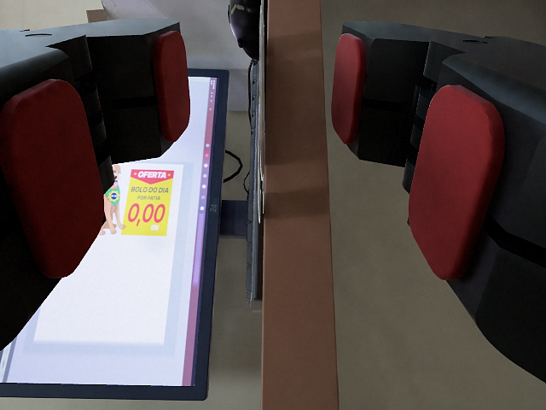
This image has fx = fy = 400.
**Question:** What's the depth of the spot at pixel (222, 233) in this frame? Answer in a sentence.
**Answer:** The spot at pixel (222, 233) appears at a camera distance of 26.2 inches.

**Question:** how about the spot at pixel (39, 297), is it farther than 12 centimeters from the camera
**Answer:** No

